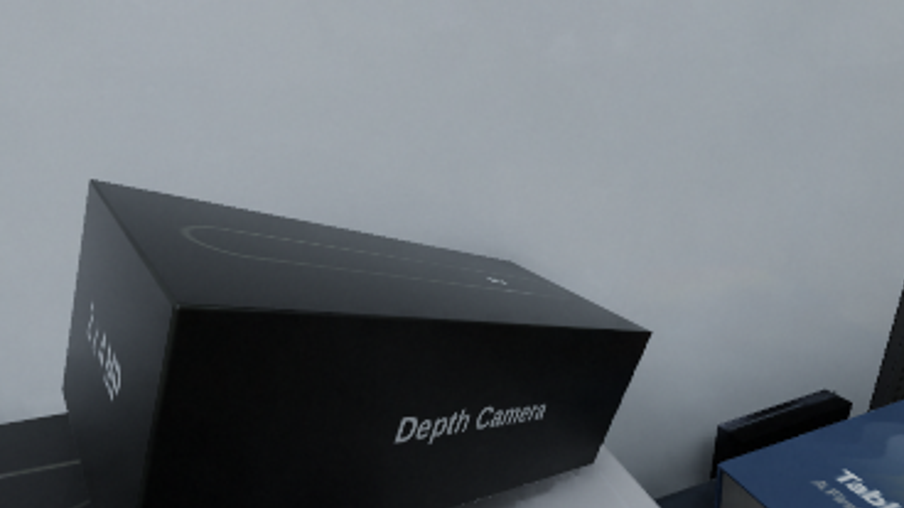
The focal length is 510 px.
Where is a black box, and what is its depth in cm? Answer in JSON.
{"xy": [187, 401], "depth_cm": 10.2}
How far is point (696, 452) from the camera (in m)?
0.414
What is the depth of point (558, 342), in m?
0.188
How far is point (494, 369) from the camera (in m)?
0.168
